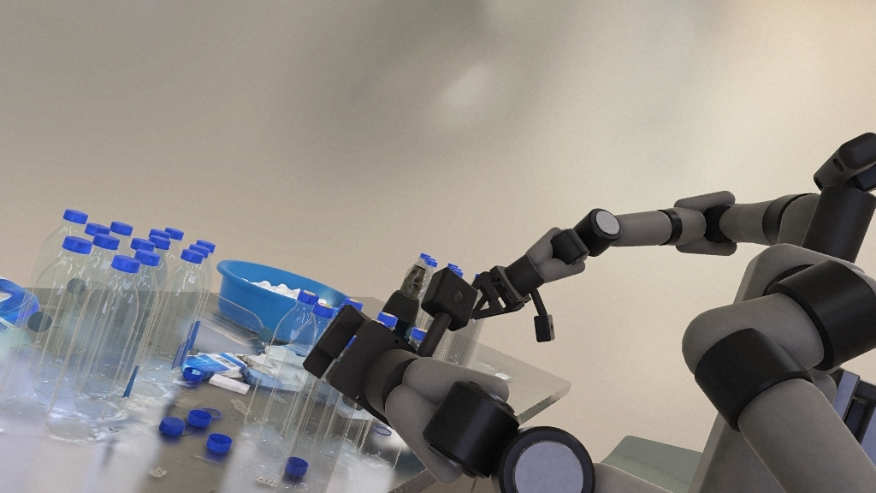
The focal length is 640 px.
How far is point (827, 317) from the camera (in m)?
0.60
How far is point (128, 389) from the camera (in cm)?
78.0
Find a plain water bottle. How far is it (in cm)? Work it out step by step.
Pixel: (74, 412)
Opposite edges: (68, 436), (128, 256)
Apparent span = √((128 - 68)² + (436 - 256)²) = 190 px
True span ≈ 20.4 cm
Depth = focal length · true span / apparent span = 640 · 20.4 / 190 = 68.7 cm
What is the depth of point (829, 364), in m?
0.62
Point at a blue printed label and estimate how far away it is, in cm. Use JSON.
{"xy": [227, 366], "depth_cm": 106.1}
